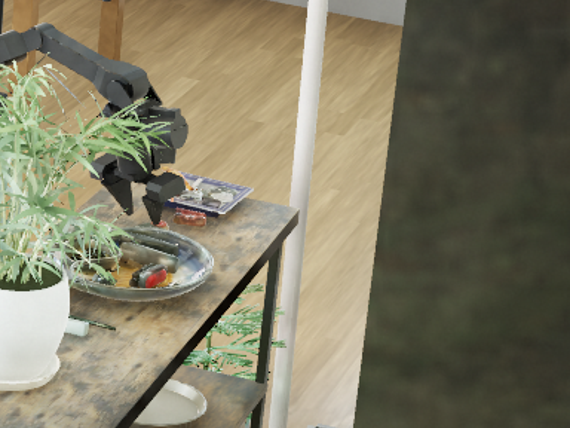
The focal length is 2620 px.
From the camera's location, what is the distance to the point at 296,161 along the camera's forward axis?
207.35 inches

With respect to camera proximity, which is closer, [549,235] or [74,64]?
[74,64]

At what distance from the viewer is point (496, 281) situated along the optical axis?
4.966 meters

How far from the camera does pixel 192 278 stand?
172.22 inches

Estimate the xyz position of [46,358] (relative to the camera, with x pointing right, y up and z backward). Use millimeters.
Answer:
(-361, -219, -3964)

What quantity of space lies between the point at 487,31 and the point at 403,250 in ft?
1.544

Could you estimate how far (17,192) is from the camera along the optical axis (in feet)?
12.695

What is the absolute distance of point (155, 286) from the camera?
4.346m

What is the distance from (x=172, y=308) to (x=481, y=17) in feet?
2.969

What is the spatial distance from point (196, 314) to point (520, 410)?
983 mm

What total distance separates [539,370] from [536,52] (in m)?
0.628

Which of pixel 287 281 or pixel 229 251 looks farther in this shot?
pixel 287 281

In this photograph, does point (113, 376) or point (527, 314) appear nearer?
point (113, 376)

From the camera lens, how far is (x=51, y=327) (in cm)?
392.6

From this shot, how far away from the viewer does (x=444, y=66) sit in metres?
4.858

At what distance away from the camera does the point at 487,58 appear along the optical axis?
190.09 inches

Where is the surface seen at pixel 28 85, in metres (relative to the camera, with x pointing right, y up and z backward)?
(-0.377, 0.189, -3.858)
